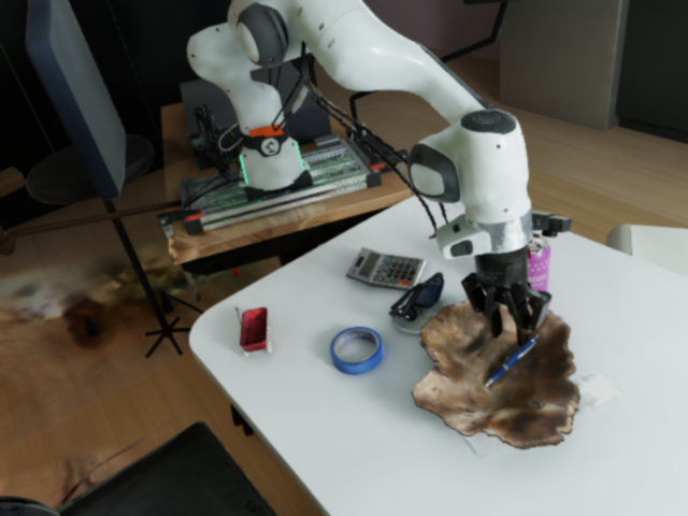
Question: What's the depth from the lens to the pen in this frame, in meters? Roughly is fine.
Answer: ~0.89 meters

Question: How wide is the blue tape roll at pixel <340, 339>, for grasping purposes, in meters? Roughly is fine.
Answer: ~0.09 meters

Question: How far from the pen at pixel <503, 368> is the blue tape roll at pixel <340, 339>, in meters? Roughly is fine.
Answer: ~0.29 meters

